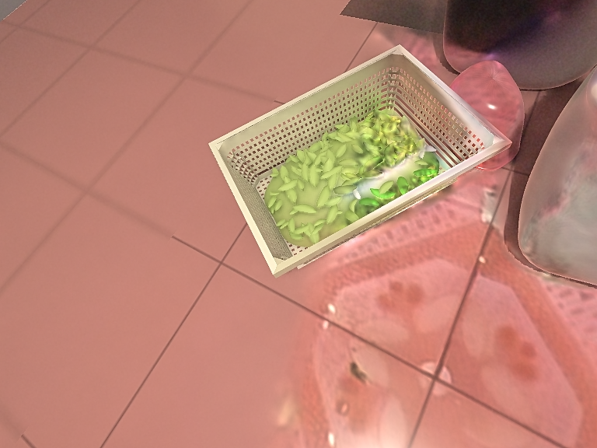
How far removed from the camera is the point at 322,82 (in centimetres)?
78.3

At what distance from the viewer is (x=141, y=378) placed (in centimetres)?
55.4

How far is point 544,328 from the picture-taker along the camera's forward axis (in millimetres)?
483

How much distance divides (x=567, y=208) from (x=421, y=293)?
8.91 inches

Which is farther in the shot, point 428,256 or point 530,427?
point 428,256

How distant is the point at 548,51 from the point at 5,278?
113.3 centimetres

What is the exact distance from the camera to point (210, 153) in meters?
0.747

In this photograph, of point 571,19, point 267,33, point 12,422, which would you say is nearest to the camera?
point 571,19

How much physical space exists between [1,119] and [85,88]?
0.258 metres

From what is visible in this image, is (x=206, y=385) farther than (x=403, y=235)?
No

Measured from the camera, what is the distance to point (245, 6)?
0.975 meters

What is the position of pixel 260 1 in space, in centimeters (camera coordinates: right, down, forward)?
(-11.1, -65.6, 97.3)

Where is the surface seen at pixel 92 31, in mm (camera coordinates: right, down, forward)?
(-666, -620, 1066)

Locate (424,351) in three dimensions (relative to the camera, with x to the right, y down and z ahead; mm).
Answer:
(190, 192, 497)

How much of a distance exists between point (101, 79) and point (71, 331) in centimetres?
70.8

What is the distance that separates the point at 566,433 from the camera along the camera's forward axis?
0.428 meters

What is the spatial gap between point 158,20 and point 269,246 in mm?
927

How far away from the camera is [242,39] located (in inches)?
35.79

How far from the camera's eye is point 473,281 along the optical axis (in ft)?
1.736

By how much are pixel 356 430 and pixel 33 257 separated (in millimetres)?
724

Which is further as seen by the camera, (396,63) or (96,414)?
(396,63)

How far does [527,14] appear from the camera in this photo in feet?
1.786

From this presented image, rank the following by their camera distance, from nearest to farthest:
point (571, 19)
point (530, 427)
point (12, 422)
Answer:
point (530, 427) < point (571, 19) < point (12, 422)
